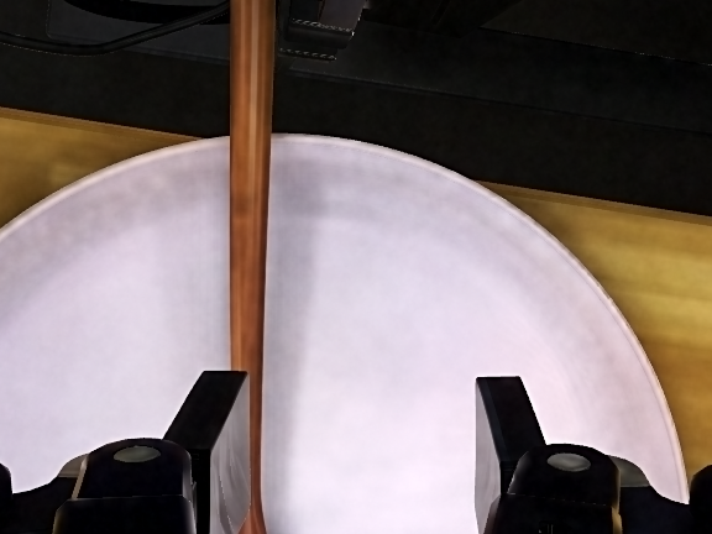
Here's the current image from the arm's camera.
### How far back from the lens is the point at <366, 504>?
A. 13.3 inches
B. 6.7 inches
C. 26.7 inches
A

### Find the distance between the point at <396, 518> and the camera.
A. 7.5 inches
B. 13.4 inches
B

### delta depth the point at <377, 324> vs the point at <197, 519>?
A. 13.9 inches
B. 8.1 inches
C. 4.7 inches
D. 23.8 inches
B

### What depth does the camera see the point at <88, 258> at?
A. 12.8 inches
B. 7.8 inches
A

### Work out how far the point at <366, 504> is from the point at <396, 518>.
0.4 inches.

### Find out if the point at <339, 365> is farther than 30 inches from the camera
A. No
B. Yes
A

